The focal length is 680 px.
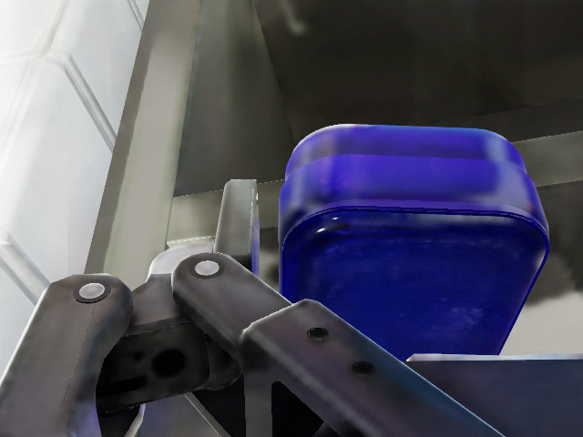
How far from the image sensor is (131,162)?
23.1 centimetres

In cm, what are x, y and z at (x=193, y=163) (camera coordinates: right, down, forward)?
(-3.5, -2.0, 24.4)

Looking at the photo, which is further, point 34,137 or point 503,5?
point 503,5

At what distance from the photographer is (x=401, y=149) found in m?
0.161

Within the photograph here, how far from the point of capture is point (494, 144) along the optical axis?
6.50 inches

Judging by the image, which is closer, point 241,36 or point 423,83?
point 241,36

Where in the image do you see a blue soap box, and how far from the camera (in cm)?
[454, 256], 16.0 cm

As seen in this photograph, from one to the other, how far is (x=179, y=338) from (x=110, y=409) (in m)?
0.017

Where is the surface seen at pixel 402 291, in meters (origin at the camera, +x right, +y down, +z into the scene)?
(0.028, 0.018, 0.170)

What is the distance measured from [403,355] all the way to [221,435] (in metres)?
0.090

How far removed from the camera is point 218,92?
0.296 m

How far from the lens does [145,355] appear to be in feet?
0.364

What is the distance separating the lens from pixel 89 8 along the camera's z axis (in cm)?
23.6

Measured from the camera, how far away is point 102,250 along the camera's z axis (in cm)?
20.7

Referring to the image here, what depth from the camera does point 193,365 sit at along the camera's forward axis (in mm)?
116

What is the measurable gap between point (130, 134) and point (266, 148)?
155 millimetres

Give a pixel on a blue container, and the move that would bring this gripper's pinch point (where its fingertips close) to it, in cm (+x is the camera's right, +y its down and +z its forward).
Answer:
[398, 135], offset (-0.6, -1.4, -0.6)

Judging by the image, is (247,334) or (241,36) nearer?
(247,334)
